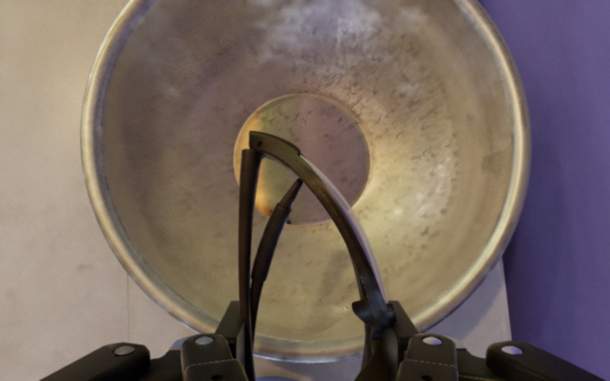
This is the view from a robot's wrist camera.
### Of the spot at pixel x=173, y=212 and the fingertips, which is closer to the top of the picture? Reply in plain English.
The spot at pixel x=173, y=212 is closer to the top edge than the fingertips.

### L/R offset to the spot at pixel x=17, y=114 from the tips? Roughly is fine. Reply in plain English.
The left/right displacement of the spot at pixel x=17, y=114 relative to the tool tip is 17 cm to the left.

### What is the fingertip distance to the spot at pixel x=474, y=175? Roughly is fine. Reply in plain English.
From the end effector fingertips to the spot at pixel x=474, y=175 it is 12 cm.

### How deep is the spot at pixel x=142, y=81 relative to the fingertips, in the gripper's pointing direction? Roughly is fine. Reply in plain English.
The fingertips would come level with the spot at pixel x=142, y=81 after a forward move of 7 cm.

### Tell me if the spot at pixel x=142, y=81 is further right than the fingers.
no

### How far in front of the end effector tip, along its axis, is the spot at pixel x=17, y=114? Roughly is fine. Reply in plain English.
The fingertips would come level with the spot at pixel x=17, y=114 after a forward move of 11 cm.

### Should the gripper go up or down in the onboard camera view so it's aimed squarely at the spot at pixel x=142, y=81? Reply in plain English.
Going by the hand-eye camera, the hand must shift toward the spot at pixel x=142, y=81 up.

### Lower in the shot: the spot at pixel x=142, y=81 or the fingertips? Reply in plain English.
The fingertips are lower in the shot.

